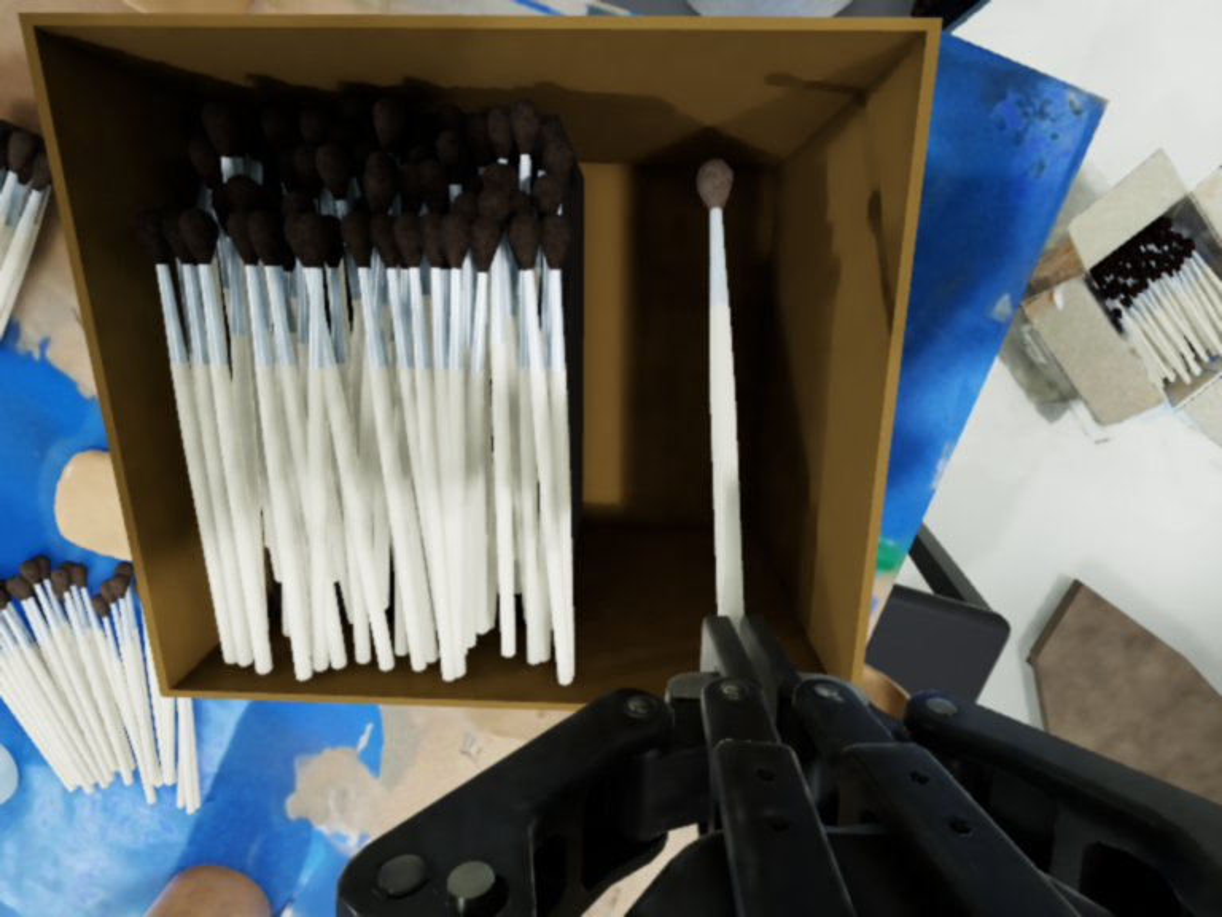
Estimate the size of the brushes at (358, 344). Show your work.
Actual size: about 24.4 cm
Endpoints: (358, 92), (358, 661)
Size in the image = 661 - 92 = 569 px
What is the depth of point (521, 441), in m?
0.261
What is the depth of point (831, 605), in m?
0.282
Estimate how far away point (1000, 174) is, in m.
0.401
